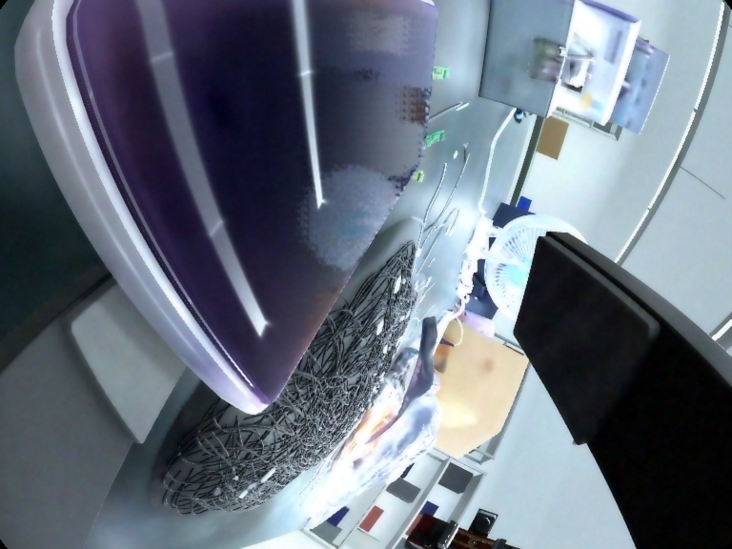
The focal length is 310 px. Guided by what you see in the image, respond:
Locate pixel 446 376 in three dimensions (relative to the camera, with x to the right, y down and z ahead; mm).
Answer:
(216, 274, 785)

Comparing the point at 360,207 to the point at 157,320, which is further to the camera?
the point at 360,207

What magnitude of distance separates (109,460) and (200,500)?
166 mm

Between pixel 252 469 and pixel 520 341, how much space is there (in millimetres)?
196

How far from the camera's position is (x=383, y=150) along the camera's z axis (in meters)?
0.100

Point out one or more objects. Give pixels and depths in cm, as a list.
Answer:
- dark curved strap [422, 383]: 47.0 cm
- light grey box [600, 78]: 21.3 cm

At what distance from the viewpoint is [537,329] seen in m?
0.061

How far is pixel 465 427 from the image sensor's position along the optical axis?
76.8 centimetres

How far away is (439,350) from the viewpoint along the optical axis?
78.8 cm

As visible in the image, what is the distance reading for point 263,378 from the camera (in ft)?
0.219

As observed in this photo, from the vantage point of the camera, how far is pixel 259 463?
18.1 centimetres

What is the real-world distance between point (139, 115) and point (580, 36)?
36.9 centimetres

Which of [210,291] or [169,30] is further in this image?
[210,291]

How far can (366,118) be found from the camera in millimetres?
79

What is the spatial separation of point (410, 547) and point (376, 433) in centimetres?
23.7

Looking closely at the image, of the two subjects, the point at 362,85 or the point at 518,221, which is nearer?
the point at 362,85

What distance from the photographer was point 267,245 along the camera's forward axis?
5.5 centimetres

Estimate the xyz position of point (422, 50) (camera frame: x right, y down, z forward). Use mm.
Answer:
(24, -95, 107)
